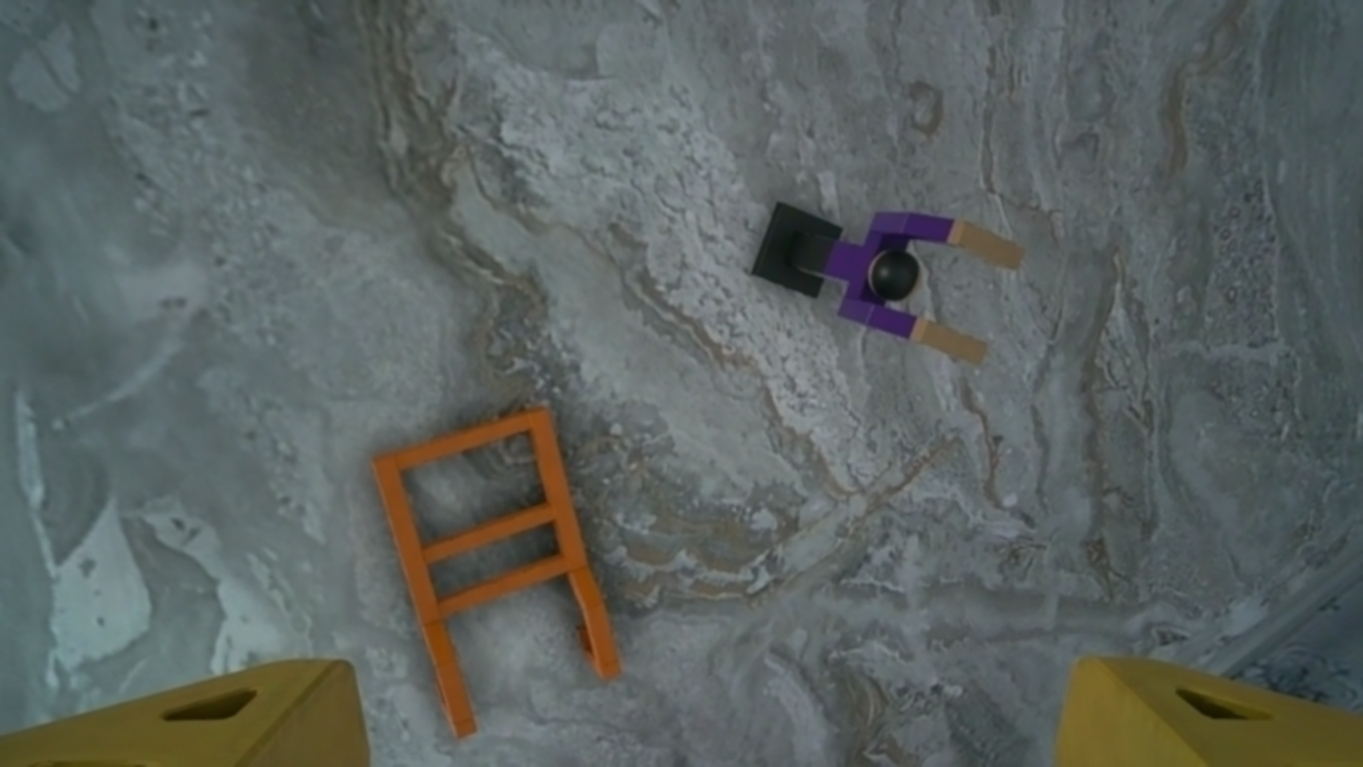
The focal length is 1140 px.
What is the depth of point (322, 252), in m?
0.252
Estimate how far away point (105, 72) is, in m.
0.228
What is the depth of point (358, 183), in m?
0.252
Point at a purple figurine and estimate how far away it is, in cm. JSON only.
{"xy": [800, 266], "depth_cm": 28.6}
